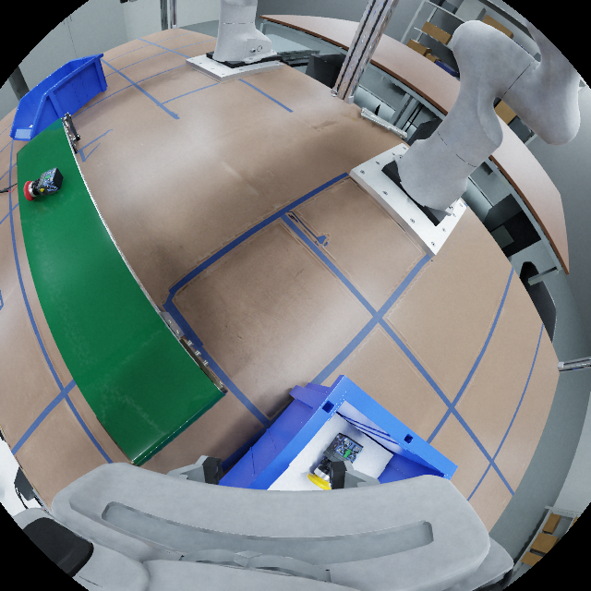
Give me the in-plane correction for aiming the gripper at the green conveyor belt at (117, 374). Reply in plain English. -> Correction is 19.5cm left and 4.3cm up.
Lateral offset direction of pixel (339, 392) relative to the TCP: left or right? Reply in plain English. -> right
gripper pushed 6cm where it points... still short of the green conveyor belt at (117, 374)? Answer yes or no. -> Yes.
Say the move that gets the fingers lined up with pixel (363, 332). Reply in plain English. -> Roughly 12.2cm right and 9.6cm up.
